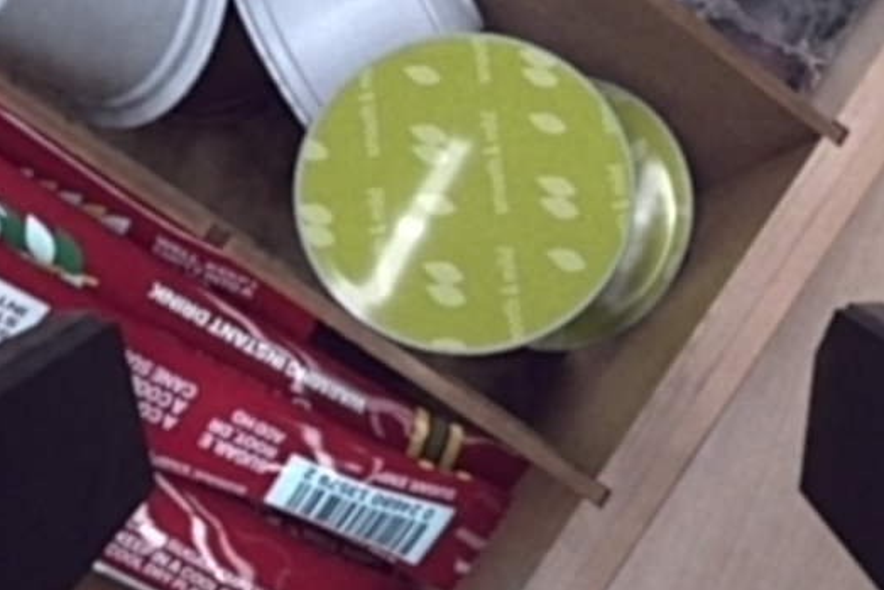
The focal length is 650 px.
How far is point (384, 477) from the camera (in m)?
0.118
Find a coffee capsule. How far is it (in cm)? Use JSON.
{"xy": [445, 256], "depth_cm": 10.0}
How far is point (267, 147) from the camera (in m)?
0.158
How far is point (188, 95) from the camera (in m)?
0.147
